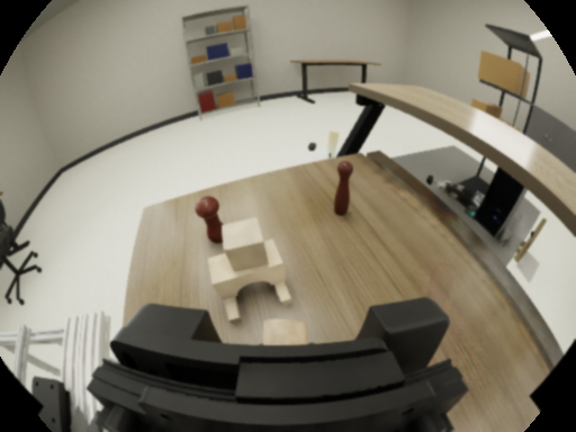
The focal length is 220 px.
Looking at the light wooden arch block at (226, 278) and the dark red knobbed cylinder at (207, 205), what sits nearer the lens is the light wooden arch block.
The distance between the lens and pixel (245, 194) is 0.32m.
In this image, the depth of pixel (393, 200) is roughly 0.29m.
